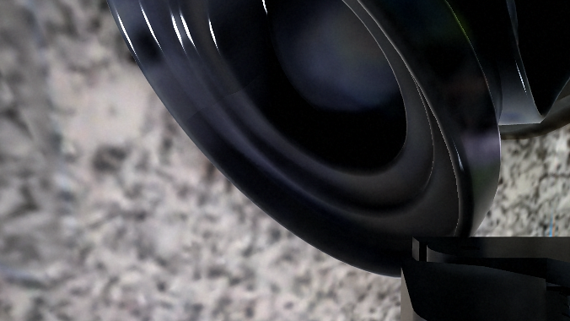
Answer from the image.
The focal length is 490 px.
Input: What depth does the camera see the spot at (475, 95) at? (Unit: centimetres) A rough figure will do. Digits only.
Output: 7
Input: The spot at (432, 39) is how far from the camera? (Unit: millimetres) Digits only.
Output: 64
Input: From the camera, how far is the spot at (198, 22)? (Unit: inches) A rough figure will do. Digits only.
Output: 5
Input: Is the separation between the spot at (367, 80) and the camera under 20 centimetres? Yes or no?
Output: yes
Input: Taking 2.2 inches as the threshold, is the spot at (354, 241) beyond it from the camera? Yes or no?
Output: yes
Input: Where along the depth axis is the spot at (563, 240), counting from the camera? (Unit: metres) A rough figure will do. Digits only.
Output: 0.08
